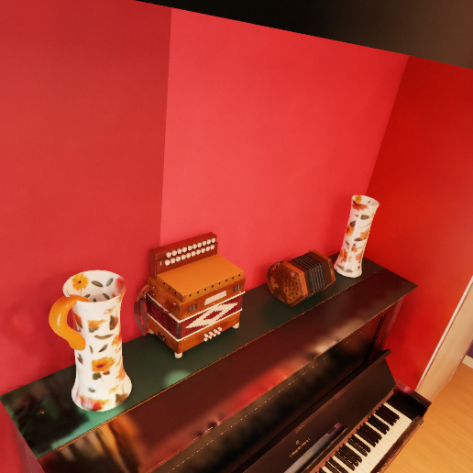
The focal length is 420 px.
### Along its longest axis, how long is the brown concertina? Tell me briefly.
Maybe 0.26 metres.

### What's the actual width of the brown button accordion? Tell me briefly.
Maybe 0.35 metres.

### What distance is the brown concertina from the camera at? Tell me briefly.
Depth: 1.50 metres.

### Wider than 0.4 metres? I mean the brown concertina. Return a boolean.
false

